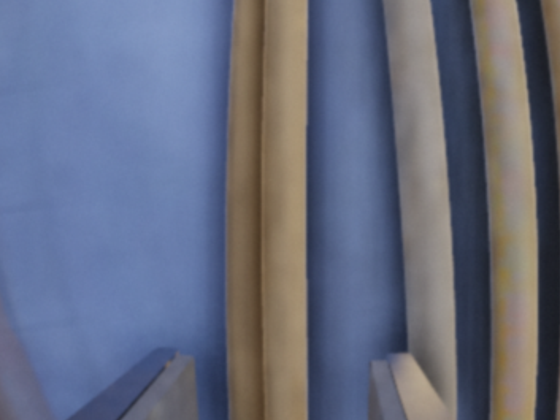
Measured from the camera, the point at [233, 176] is 9.6 centimeters away.
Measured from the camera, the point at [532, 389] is 9.2 centimeters away.
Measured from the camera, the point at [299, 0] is 8.9 centimeters away.
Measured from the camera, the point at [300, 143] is 9.2 centimeters away.
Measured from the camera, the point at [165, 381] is 7.7 centimeters away.
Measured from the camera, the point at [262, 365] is 9.9 centimeters away.
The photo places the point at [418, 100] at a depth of 8.9 centimeters.
